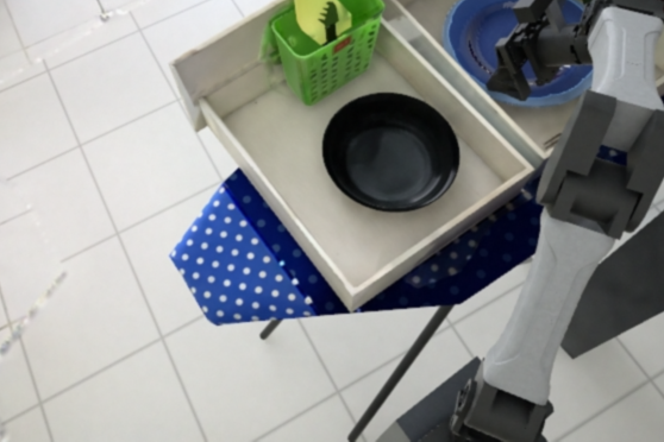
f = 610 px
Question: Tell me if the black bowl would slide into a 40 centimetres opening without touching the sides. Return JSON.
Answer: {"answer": true}

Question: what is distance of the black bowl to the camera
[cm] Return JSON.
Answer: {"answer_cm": 94.3}

